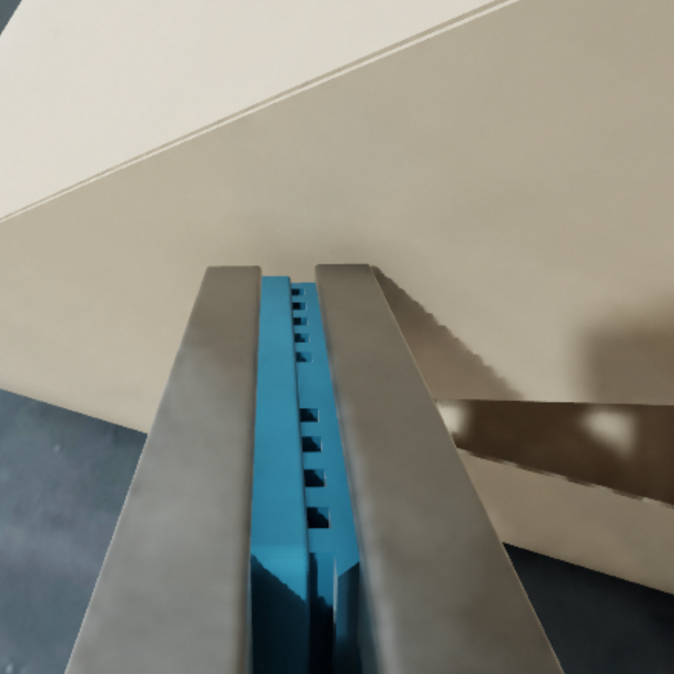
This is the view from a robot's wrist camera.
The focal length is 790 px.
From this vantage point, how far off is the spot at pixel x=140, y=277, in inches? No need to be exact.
About 4 in.
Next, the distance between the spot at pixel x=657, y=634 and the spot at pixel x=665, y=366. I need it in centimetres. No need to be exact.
approx 13 cm
